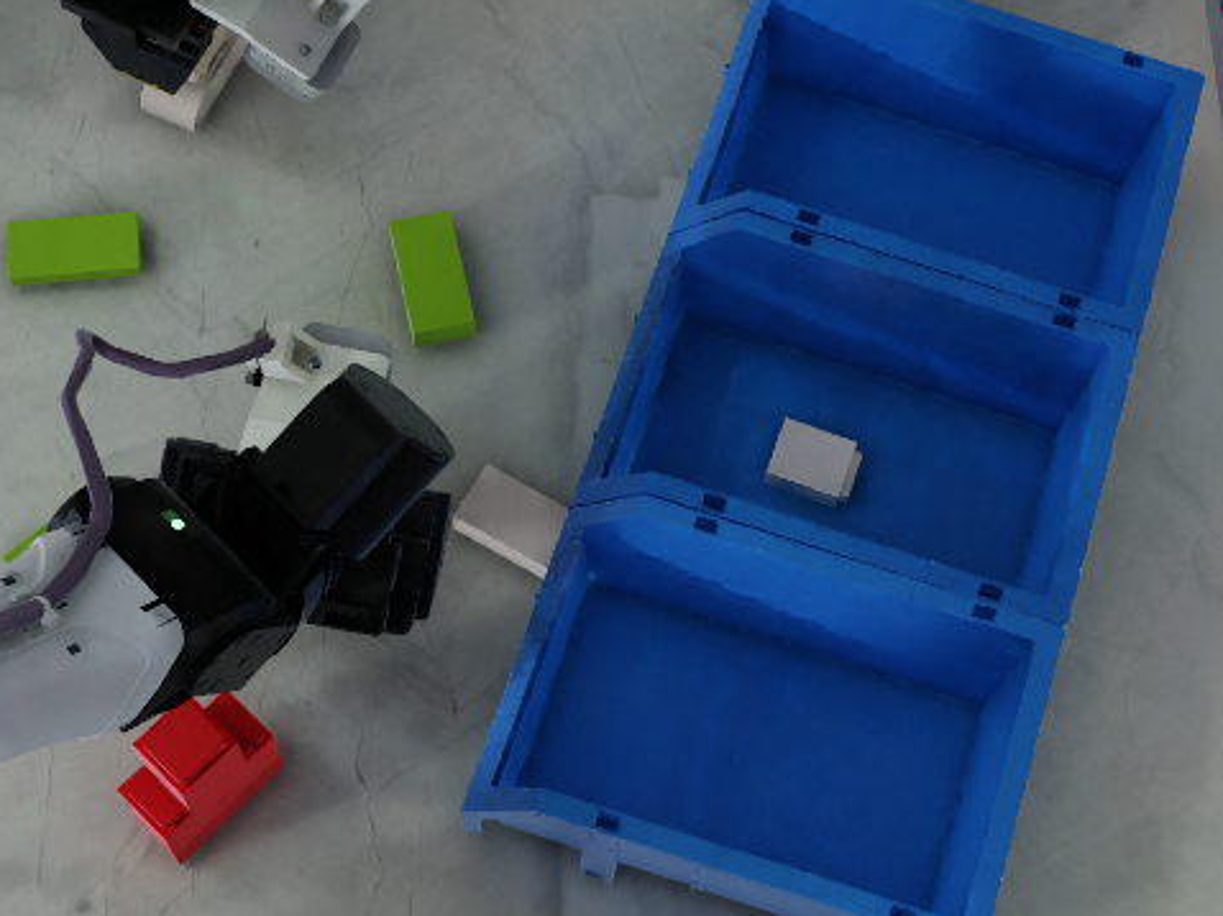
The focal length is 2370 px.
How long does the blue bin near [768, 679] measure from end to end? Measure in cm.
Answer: 23.7 centimetres
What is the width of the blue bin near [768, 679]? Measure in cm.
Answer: 16.7 centimetres
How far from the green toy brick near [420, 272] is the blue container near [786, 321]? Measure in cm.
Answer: 18.8 centimetres
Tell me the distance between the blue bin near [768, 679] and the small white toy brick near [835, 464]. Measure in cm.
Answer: 11.3 centimetres
